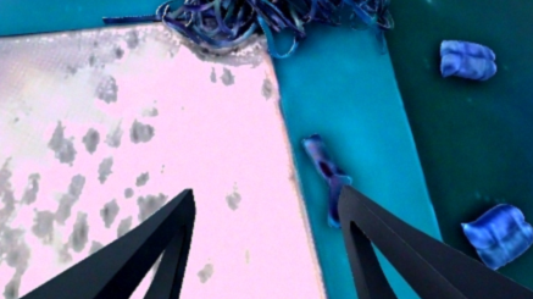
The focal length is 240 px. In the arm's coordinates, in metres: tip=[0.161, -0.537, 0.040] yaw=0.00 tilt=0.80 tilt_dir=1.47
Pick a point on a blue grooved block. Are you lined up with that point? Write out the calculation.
Blue grooved block: at (495, 225)
Going straight down, the gripper lands at: (254, 199)
Offset right in the picture ≈ 0.187 m
Offset up in the picture ≈ -0.019 m
Picture right, in the arm's axes = (cos(yaw), sin(yaw)) = (cos(0.00), sin(0.00)) = (1.000, 0.000)
Picture up, in the arm's axes = (-sin(yaw), cos(yaw)) = (0.000, 1.000)
Move = offset right * picture right + offset up * picture up = 0.187 * (1.000, 0.000) + (-0.019) * (0.000, 1.000) = (0.187, -0.019) m
Target = tip + move = (0.161, -0.537) + (0.187, -0.019) = (0.348, -0.556) m
Distance to move = sqrt(0.187^2 + (-0.019)^2) = 0.188 m
Lined up (within 0.02 m)? 0.188 >= 0.02, so no
